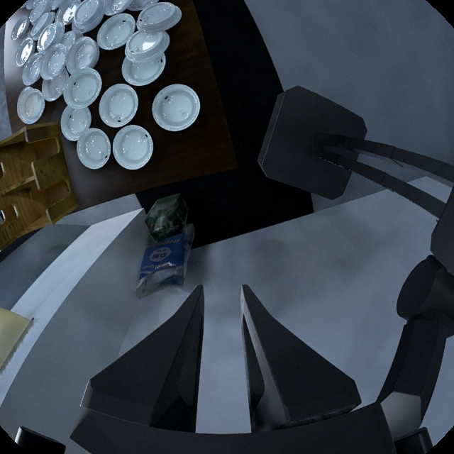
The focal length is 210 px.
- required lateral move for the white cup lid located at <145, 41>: left
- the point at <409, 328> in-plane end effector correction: right 29.0 cm / down 15.7 cm
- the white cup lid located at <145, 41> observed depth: 25.3 cm
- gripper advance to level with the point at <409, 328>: 2.9 cm
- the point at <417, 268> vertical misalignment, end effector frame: down 12.2 cm
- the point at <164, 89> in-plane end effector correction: left 10.8 cm / up 16.2 cm
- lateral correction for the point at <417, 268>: right 38.0 cm
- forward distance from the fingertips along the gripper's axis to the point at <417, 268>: 13.0 cm
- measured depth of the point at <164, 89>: 31.5 cm
